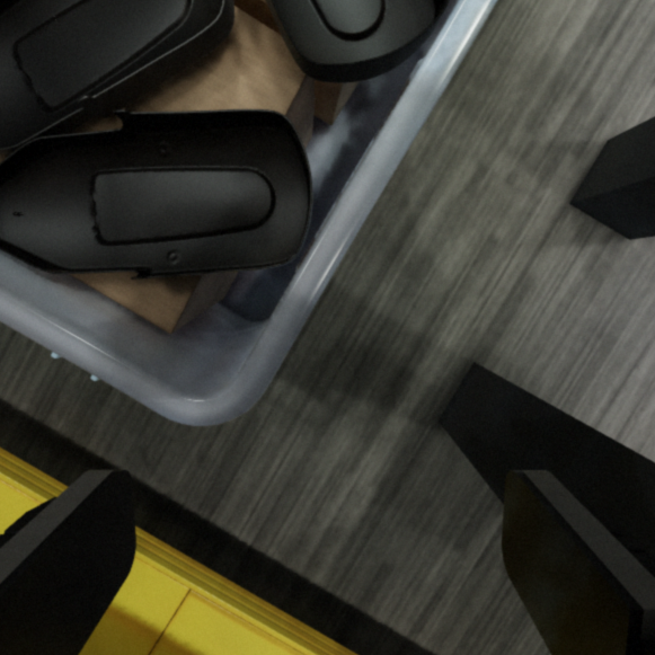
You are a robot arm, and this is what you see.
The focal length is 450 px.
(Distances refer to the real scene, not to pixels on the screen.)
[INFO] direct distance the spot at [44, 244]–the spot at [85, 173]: 3.2 inches
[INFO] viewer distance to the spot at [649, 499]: 15.4 inches
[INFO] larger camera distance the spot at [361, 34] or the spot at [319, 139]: the spot at [319, 139]
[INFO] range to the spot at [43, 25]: 16.4 inches
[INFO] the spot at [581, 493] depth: 18.4 inches
